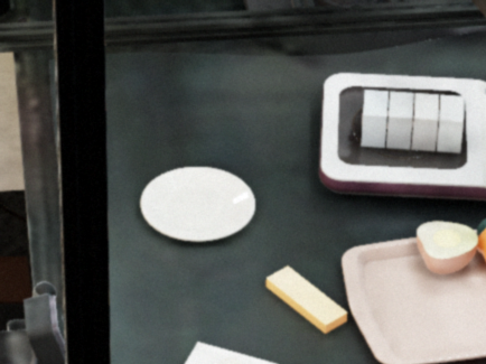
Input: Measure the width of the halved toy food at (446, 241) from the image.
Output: about 0.05 m
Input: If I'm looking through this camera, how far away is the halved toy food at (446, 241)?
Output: about 1.95 m
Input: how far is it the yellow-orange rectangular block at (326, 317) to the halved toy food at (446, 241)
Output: about 0.13 m
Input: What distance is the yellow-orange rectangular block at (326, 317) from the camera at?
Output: about 1.91 m
